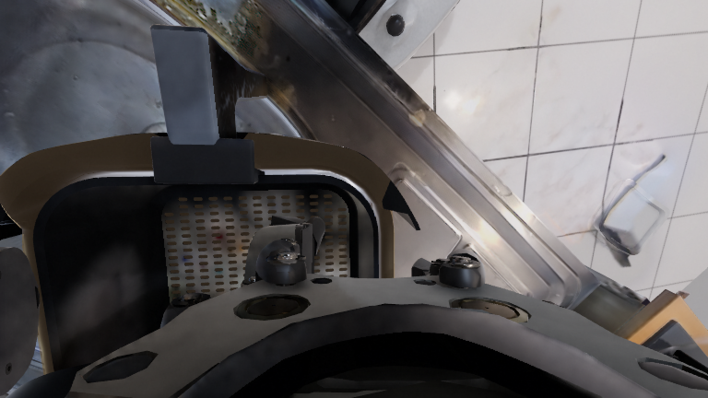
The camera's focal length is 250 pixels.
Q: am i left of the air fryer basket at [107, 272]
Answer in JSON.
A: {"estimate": false}
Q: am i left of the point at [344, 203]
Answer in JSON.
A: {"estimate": false}
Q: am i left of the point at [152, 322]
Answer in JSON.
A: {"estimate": false}
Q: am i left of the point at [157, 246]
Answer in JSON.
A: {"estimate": false}
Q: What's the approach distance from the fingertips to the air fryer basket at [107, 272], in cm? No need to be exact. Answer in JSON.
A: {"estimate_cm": 5}
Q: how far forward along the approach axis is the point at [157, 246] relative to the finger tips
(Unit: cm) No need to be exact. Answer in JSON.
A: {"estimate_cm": 11}
